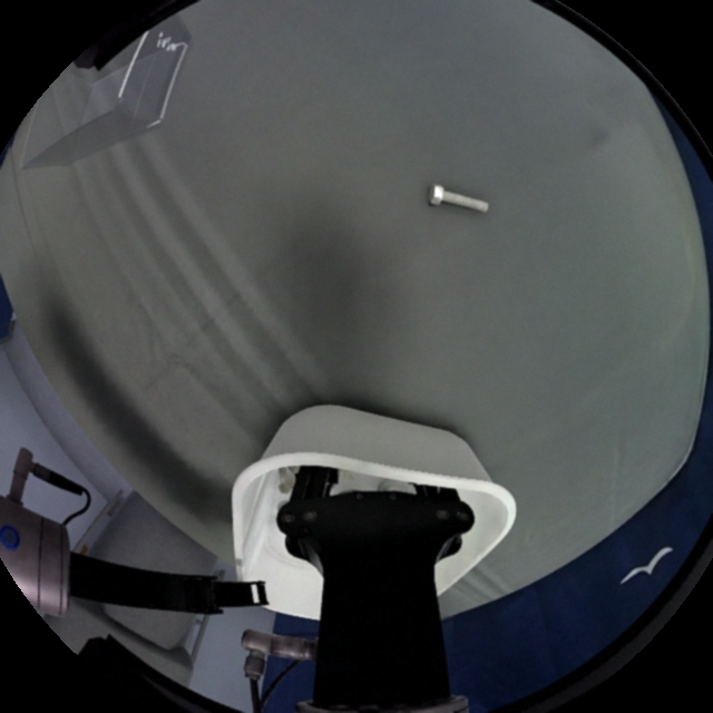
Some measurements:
Question: I need the offset from my fingertips to the bolt located at (450, 197) along my own left/right, up/down and forward/back axes.
Answer: right: 0.038 m, up: 0.147 m and forward: 0.008 m

Question: wrist view, fingers at the spot at pixel (132, 499), up or down?
Answer: down

Question: The spot at pixel (132, 499): still ahead of the fingertips after they advance 0.04 m in the direction they face?
Answer: no

